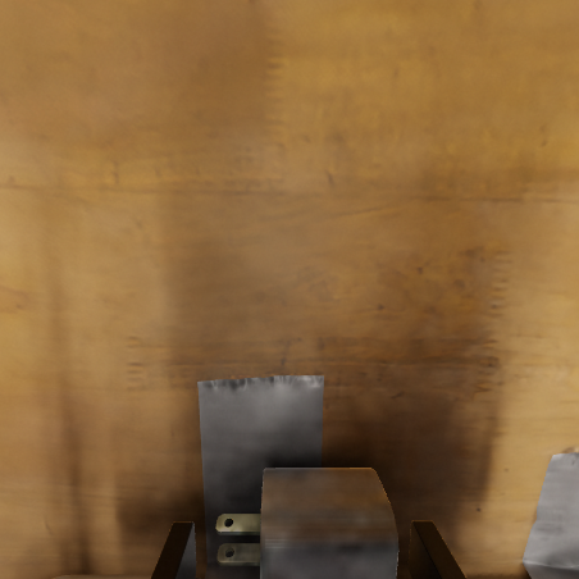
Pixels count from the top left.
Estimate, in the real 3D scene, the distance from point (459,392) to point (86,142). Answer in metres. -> 0.157 m
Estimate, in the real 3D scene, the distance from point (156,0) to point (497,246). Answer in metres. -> 0.134 m
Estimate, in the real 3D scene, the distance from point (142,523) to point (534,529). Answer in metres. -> 0.162 m
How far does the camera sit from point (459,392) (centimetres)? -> 10.7 cm
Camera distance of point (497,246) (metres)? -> 0.099 m
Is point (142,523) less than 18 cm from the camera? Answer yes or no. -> Yes
